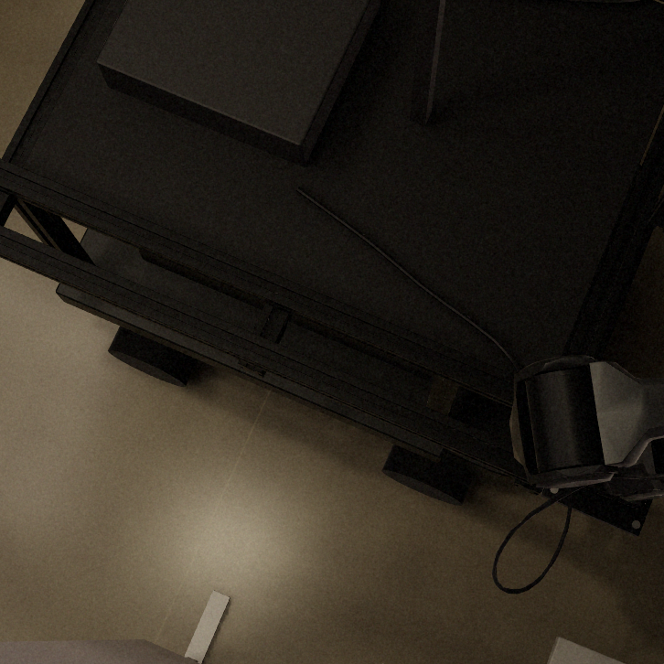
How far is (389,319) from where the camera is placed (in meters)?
1.506

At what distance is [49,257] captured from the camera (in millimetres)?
1512

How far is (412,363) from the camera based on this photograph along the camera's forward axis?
1489mm

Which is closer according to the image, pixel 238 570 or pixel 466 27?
pixel 466 27

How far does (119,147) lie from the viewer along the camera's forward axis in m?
1.560

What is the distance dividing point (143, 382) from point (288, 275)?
31.02 inches

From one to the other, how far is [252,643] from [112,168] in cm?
92.1

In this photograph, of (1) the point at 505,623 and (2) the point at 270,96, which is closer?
(2) the point at 270,96

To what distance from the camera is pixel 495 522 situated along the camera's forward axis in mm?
2179

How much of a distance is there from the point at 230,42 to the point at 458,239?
346mm

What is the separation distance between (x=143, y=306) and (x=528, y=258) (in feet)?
1.455

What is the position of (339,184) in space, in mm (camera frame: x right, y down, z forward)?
(9, -173, 1543)

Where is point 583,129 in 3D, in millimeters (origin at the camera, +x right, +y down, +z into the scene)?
(297, -240, 1552)

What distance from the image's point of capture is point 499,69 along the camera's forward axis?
1571 millimetres

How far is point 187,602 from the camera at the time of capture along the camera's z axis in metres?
2.162

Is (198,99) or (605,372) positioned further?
(198,99)

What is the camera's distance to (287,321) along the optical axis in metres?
1.534

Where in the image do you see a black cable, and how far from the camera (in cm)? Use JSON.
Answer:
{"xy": [423, 285], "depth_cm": 150.7}
